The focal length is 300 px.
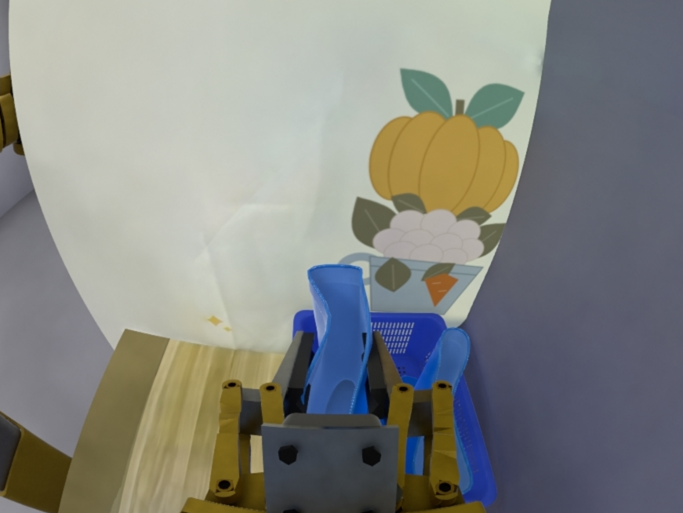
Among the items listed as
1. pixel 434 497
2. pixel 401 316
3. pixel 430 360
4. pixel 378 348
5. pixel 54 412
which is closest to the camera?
pixel 434 497

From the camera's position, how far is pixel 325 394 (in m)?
0.29

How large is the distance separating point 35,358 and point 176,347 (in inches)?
56.91

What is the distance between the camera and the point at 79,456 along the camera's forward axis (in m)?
0.28

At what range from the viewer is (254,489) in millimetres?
73

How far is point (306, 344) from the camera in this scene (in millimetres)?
182

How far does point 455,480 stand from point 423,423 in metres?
0.05

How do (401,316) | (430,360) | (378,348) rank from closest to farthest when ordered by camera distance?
(378,348) < (430,360) < (401,316)

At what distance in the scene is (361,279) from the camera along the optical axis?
0.667 ft

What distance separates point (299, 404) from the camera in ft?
0.46

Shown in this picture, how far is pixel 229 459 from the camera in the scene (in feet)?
0.26

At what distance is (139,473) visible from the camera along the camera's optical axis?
12.05 inches

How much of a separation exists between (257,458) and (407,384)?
1.257 feet

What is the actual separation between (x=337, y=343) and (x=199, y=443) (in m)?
0.32

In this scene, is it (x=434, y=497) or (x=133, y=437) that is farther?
(x=133, y=437)

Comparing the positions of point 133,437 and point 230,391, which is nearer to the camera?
point 230,391

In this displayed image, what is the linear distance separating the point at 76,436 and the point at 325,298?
1.45 metres

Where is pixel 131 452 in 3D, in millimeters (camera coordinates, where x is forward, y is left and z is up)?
(328, 332, -311)

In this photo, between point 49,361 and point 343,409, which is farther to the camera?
point 49,361

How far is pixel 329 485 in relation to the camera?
4.9 cm

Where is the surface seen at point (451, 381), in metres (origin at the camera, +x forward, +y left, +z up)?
(0.275, -0.111, -0.127)

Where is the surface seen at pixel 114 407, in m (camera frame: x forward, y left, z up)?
(0.376, 0.393, -0.263)

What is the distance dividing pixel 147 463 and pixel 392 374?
452 mm
